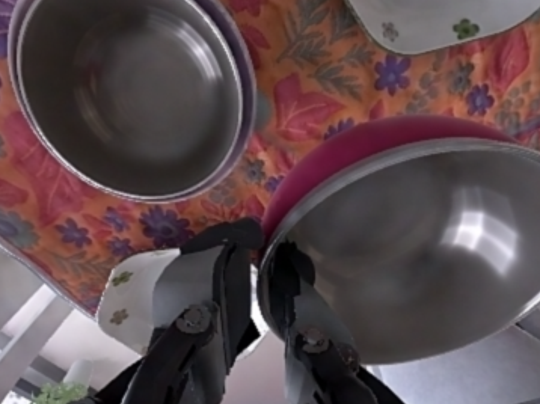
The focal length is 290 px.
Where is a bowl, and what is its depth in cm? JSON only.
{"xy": [112, 91], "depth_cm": 21.0}
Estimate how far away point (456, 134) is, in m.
0.09
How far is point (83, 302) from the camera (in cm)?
33.8
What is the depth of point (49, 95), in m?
0.18
